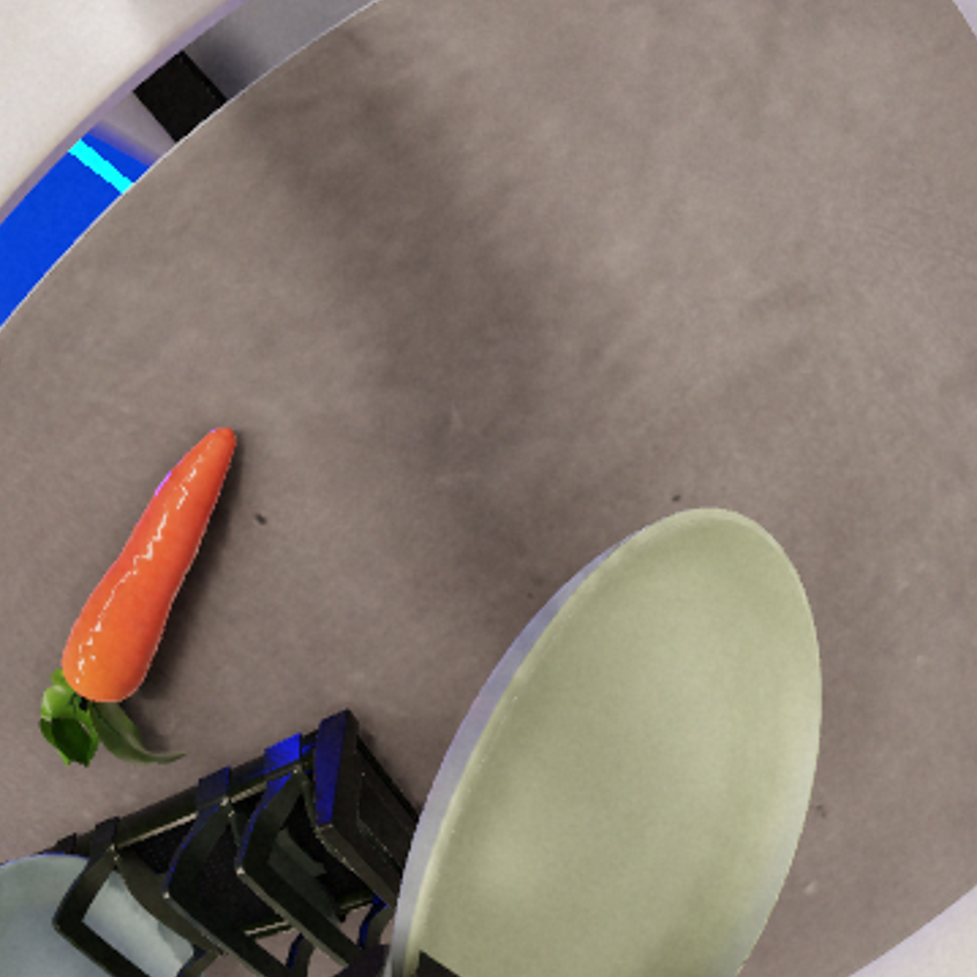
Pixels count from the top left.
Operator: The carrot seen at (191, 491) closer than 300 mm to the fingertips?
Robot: Yes.
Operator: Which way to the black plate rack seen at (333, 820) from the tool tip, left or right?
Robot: Left.
